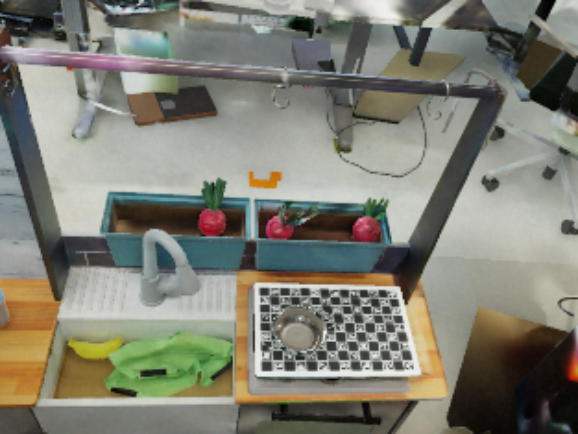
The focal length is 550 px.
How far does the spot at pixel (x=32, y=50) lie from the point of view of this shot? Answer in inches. 28
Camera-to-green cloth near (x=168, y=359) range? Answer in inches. 42
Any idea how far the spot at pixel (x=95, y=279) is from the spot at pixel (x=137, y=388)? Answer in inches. 9
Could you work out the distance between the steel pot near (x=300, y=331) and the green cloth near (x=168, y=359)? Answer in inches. 10
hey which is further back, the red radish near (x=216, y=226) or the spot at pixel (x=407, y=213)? spot at pixel (x=407, y=213)
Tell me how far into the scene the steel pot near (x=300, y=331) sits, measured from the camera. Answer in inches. 40
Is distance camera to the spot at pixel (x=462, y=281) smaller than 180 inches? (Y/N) Y
